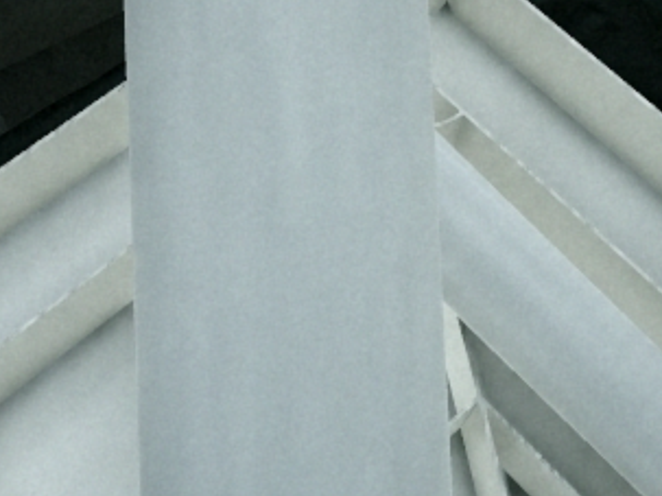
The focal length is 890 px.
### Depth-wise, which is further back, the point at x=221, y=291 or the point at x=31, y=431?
the point at x=31, y=431

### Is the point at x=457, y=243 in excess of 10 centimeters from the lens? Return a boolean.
true

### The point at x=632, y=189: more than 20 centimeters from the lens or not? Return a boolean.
true

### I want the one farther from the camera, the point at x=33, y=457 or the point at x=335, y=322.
the point at x=33, y=457

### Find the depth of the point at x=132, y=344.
34.0 centimeters

